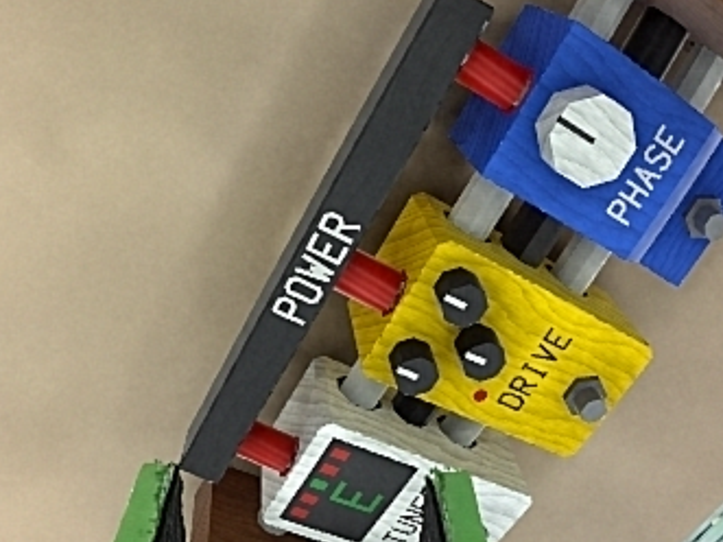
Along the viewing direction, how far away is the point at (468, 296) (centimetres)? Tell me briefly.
The point at (468, 296) lies at roughly 21.3cm from the camera.

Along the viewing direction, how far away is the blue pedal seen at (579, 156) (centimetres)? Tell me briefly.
The blue pedal seen at (579, 156) lies at roughly 19.7cm from the camera.

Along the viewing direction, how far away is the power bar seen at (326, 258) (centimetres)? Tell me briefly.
The power bar seen at (326, 258) lies at roughly 21.6cm from the camera.

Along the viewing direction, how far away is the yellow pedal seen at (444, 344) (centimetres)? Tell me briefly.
The yellow pedal seen at (444, 344) lies at roughly 23.4cm from the camera.

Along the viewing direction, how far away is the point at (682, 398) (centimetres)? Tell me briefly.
The point at (682, 398) lies at roughly 32.9cm from the camera.

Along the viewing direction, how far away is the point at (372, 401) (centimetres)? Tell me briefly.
The point at (372, 401) lies at roughly 26.4cm from the camera.

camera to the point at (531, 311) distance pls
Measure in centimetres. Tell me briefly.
In camera coordinates, the point at (531, 311) has a depth of 23.2cm.

